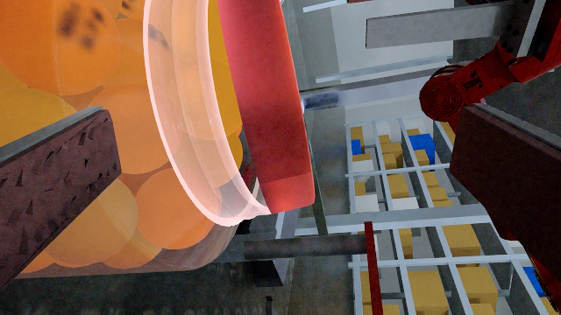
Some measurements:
Q1. From the tips of the fingers, how far forward along the approach axis is the red lid?
A1. The remaining forward travel before the fingers are even with the red lid is 25 mm.

Q2. Report the depth value at pixel [501, 14].
A2. The camera is separated from pixel [501, 14] by 228 mm.

Q3. pixel [556, 15] or pixel [290, 191] closer to fingers
A3. Of pixel [290, 191] and pixel [556, 15], the fingertips are closer to pixel [290, 191].

